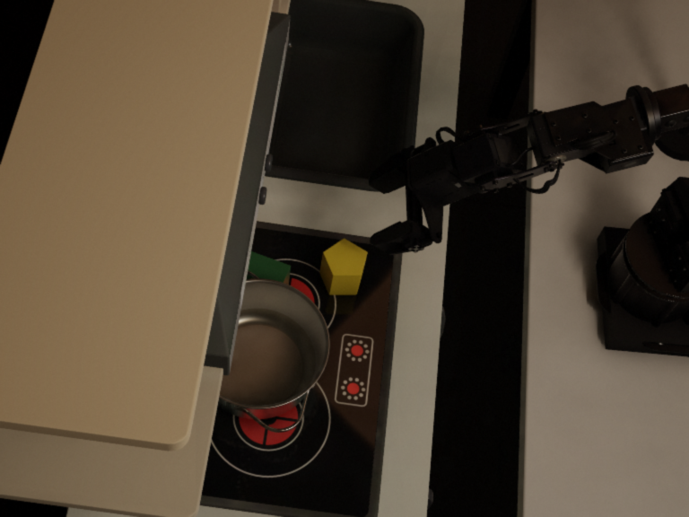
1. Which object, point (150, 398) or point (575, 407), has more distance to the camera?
point (575, 407)
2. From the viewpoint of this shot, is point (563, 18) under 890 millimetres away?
no
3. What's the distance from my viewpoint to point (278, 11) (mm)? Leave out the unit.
795
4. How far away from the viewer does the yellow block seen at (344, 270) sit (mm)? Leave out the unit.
948
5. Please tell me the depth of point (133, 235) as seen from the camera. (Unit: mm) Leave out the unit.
538
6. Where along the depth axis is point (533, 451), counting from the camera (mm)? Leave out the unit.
1052
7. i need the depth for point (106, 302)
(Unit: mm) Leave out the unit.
518
